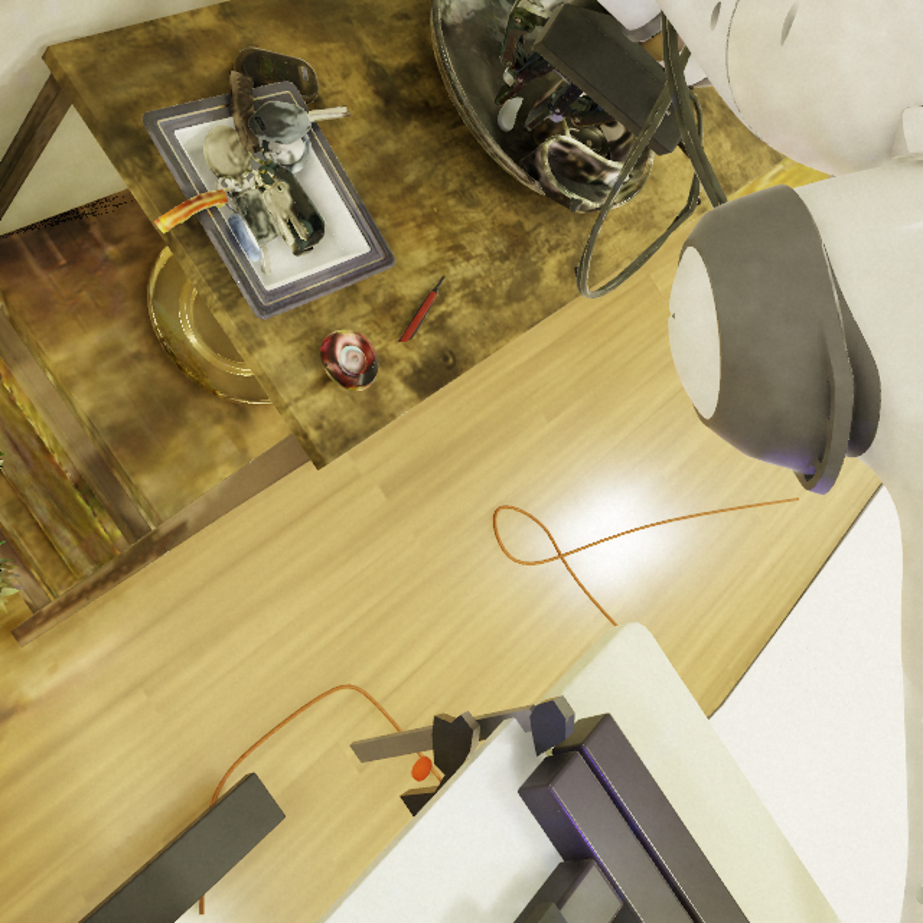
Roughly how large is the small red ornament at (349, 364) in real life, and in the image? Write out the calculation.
Real span ≈ 4.5 cm
Opposite edges: (349, 330), (349, 390)
Span in pixels = 390 - 330 = 60 px
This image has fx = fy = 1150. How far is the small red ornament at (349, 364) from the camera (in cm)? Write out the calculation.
Depth = focal length * real span / span in pixels = 1150 * 4.5 / 60 = 86.2 cm
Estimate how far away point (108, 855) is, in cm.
137.6
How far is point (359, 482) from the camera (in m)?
1.775
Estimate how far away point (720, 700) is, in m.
2.103
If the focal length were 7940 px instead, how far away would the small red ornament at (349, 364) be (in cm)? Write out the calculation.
Depth = focal length * real span / span in pixels = 7940 * 4.5 / 60 = 595.5 cm
